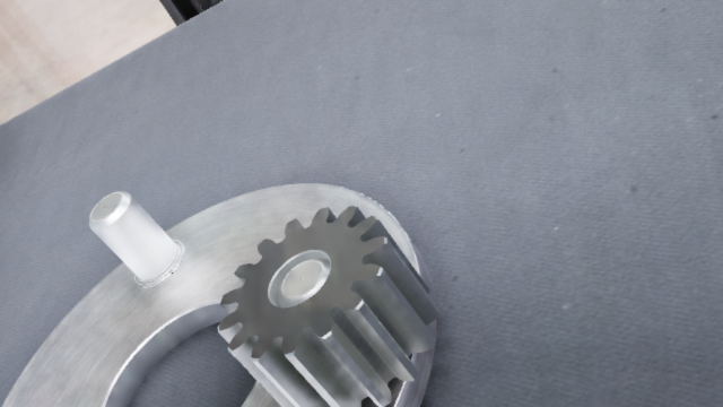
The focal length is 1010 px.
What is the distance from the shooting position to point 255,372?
0.22m

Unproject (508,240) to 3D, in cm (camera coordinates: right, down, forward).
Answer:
(3.6, 0.9, 24.5)

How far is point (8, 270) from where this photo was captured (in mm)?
368

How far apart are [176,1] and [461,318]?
540mm

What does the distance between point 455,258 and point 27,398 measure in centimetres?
13.1

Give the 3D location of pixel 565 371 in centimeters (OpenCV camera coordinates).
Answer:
(4.2, 3.5, 20.9)

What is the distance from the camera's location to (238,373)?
26.1 centimetres

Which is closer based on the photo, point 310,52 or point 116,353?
point 116,353

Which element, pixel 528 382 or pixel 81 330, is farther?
pixel 81 330

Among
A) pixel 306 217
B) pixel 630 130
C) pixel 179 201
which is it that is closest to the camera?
pixel 630 130

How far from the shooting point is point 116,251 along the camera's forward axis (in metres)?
0.29

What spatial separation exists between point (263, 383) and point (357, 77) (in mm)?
145

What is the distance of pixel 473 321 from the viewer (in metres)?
0.23

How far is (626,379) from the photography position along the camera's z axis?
20.0 cm

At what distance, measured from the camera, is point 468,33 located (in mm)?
320

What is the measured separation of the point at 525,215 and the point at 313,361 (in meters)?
0.07

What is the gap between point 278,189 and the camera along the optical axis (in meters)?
0.30
